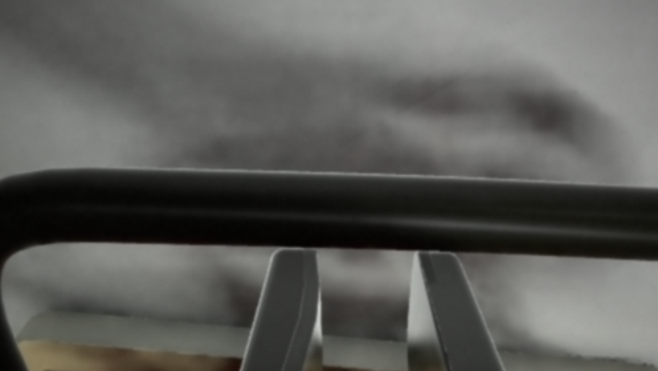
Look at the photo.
How far does the camera sit from the light wooden box at [69, 370] in millimetres?
Answer:
Its depth is about 112 mm.
How far does the camera sit from the spot at pixel [28, 322] in millimetres?
Answer:
Its depth is about 114 mm.
How far does the camera sit from the spot at pixel [148, 100] in millimetres?
Answer:
Its depth is about 91 mm.
How far does the camera sit from the spot at pixel [462, 62] in millimetres?
Answer:
Its depth is about 86 mm.
